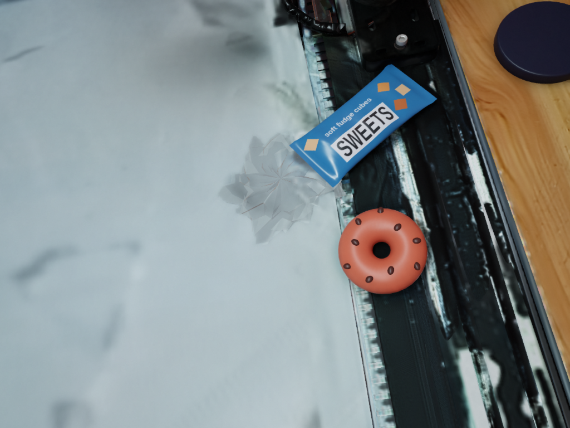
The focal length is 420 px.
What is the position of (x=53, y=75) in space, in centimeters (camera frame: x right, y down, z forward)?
(-26.0, -15.5, 47.0)

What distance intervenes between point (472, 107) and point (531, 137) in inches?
2.23

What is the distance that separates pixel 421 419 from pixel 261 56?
356 mm

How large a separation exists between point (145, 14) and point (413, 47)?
0.30m

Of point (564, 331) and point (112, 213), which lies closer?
point (564, 331)

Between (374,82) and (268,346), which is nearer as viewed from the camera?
(268,346)

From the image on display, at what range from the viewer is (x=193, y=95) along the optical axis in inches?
16.84

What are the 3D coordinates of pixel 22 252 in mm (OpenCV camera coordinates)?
(-251, 37, 399)

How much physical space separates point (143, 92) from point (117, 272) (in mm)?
191

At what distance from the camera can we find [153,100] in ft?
1.42

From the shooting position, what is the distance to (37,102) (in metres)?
0.46

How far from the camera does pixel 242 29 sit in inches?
17.56

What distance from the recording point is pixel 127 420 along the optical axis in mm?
331

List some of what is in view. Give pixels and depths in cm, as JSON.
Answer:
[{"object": "orange donut", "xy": [355, 242], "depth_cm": 32.8}, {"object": "crumpled plastic film", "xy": [284, 193], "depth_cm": 36.7}, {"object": "blue candy bag", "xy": [350, 145], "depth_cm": 36.4}]

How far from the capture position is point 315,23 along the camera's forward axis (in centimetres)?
41.3

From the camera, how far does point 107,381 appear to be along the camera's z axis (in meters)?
0.34

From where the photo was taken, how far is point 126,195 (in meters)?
0.40

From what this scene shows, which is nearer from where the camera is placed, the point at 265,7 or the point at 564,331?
the point at 564,331
